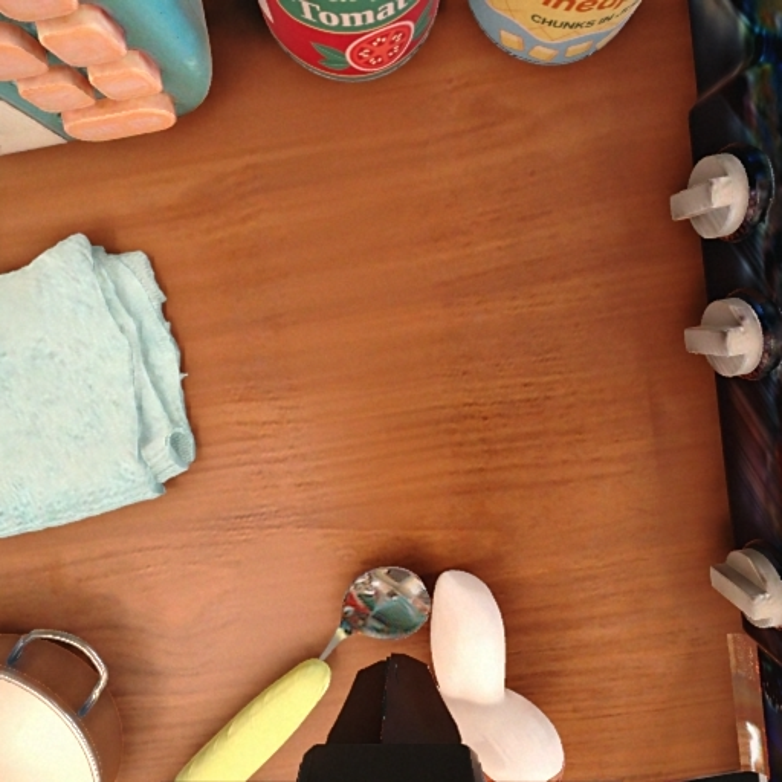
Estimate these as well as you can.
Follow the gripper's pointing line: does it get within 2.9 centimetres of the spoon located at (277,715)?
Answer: no
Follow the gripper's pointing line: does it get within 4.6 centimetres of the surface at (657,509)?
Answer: no
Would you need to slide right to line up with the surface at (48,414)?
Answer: no
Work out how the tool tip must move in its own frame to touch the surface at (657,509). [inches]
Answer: right: 4.2 inches / up: 1.1 inches / forward: 2.8 inches
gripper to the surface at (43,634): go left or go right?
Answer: left
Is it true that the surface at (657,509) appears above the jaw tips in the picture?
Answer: yes
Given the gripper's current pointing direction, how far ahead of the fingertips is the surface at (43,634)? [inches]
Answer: about 1.6 inches
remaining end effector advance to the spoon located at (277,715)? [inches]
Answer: about 2.1 inches
